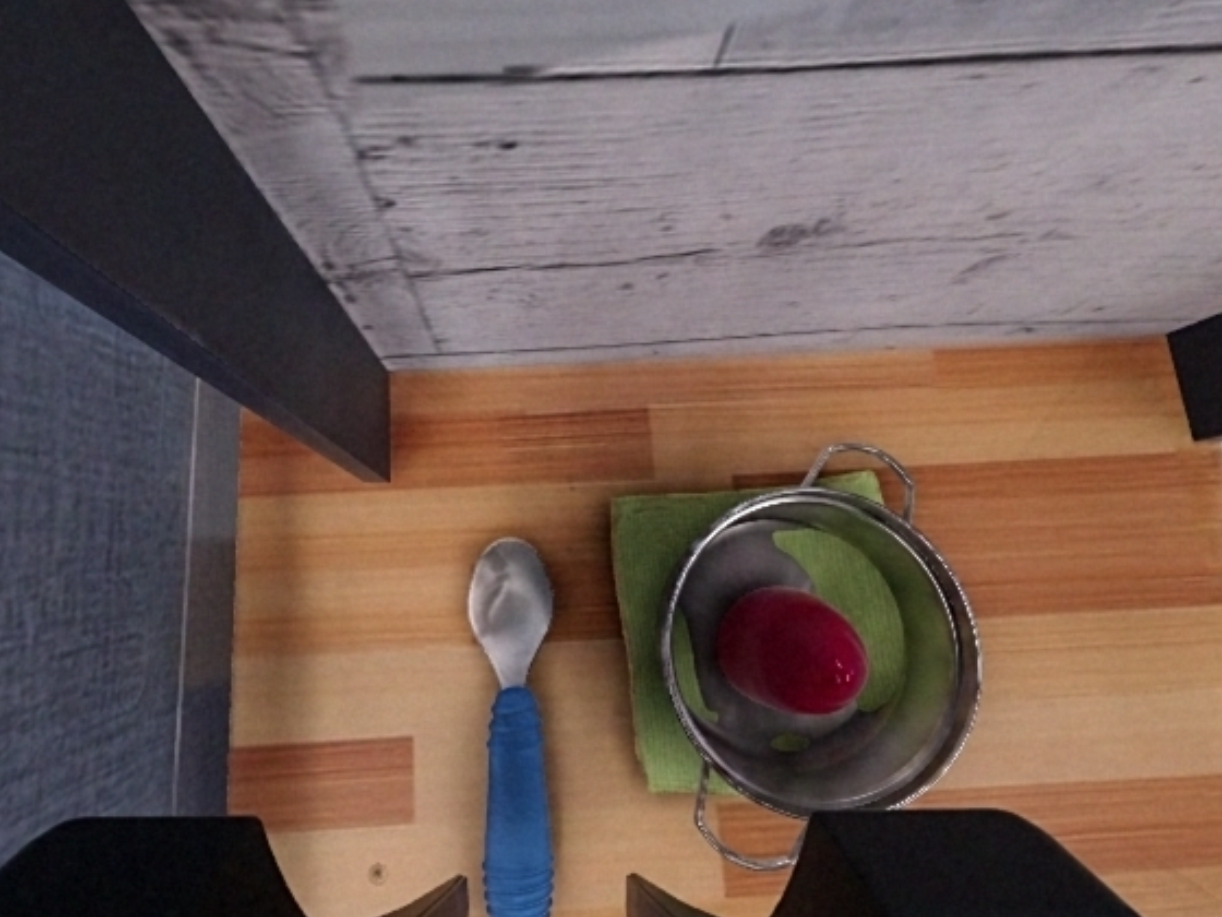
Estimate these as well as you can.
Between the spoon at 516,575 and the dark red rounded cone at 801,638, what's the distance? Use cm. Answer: 9.7 centimeters
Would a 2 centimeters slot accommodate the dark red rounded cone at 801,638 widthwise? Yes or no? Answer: No
